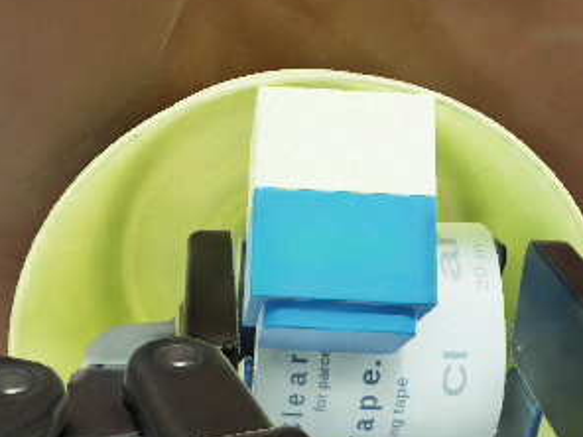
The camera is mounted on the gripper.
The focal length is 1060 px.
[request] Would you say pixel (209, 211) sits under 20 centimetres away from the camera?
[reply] nope
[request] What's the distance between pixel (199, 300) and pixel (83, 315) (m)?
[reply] about 0.110 metres
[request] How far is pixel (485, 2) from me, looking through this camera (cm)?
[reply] about 23.9 centimetres
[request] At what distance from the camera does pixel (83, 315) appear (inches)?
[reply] about 9.6 inches
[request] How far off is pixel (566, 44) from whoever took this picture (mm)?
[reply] about 244 millimetres
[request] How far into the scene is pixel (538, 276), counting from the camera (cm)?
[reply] about 16.4 centimetres
